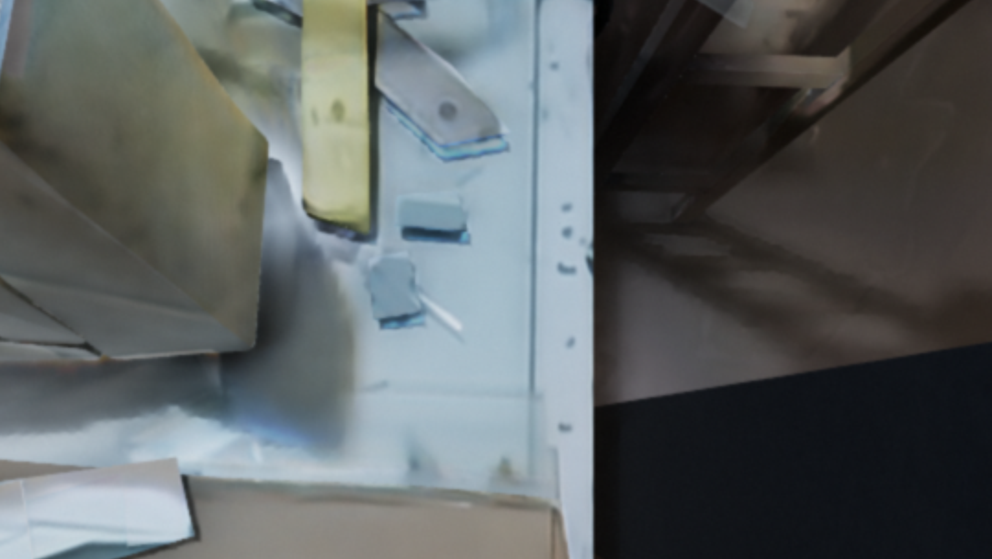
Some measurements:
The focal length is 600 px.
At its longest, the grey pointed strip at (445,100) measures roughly 0.043 m.
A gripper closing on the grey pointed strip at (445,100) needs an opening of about 0.021 m.
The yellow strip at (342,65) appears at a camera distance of 0.175 m.
